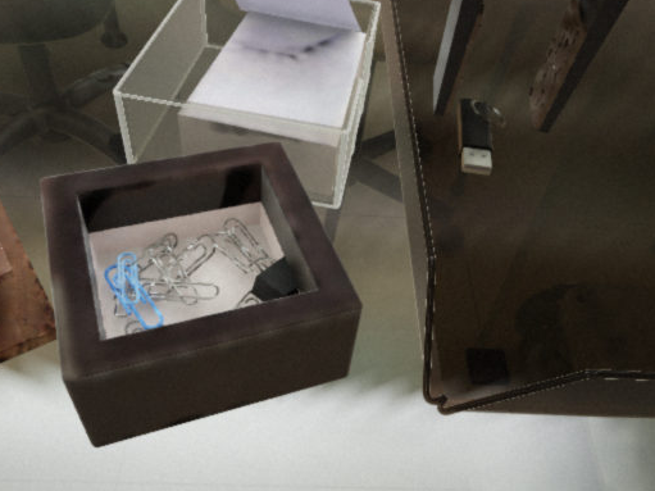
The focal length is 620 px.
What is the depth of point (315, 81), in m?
0.267
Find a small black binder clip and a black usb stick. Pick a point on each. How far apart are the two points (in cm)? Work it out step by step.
Small black binder clip: at (278, 283), depth: about 19.4 cm
Black usb stick: at (472, 145), depth: about 27.2 cm
Difference across the image: about 9.8 cm
Depth difference = 27.2 - 19.4 = 7.8 cm
Distance = sqrt(difference across the image^2 + depth difference^2) = sqrt(9.8^2 + 7.8^2) = 12.5 cm
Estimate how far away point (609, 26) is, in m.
0.219
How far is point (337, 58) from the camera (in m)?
0.280
